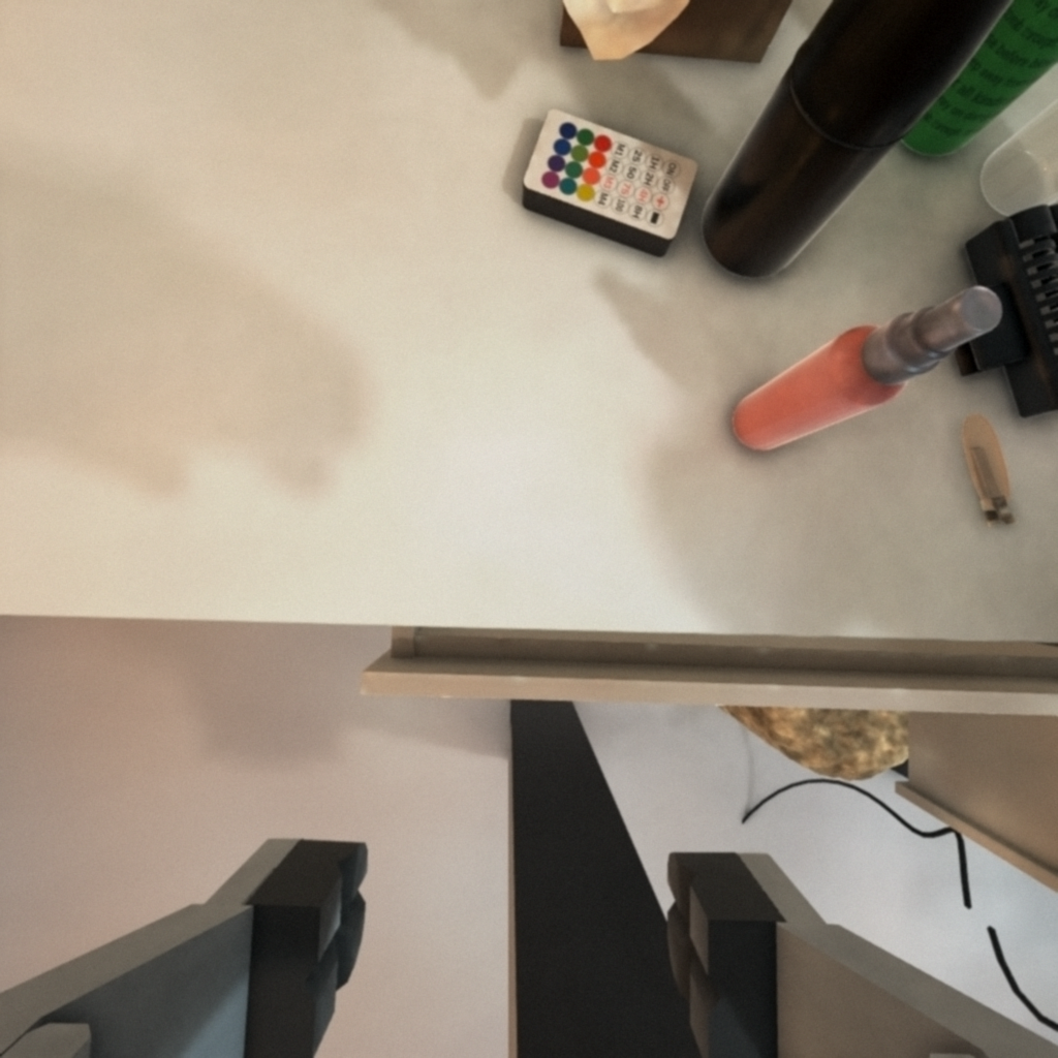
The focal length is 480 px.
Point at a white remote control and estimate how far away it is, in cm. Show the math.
Location: (599, 175)
Edges: (531, 156), (683, 211)
Apparent span = √((683 − 531)² + (211 − 156)²) = 162 px
Physical span ≈ 7.8 cm
Distance from the camera = focal length × physical span ÷ apparent span = 480 × 7.8 ÷ 162 = 23.1 cm
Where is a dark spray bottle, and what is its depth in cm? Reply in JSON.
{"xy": [888, 42], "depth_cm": 14.4}
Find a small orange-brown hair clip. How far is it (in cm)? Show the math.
Location: (985, 437)
Edges: (972, 414), (1003, 522)
Apparent span = √((1003 − 972)² + (522 − 414)²) = 112 px
Physical span ≈ 5.6 cm
Distance from the camera = focal length × physical span ÷ apparent span = 480 × 5.6 ÷ 112 = 24.0 cm
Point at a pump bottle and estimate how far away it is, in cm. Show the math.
Location: (795, 402)
Edges: (799, 362), (830, 425)
Apparent span = √((830 − 799)² + (425 − 362)²) = 70 px
Physical span ≈ 2.8 cm
Distance from the camera = focal length × physical span ÷ apparent span = 480 × 2.8 ÷ 70 = 19.2 cm
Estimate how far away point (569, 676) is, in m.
0.275
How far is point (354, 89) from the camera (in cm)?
24.4
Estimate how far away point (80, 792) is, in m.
1.055
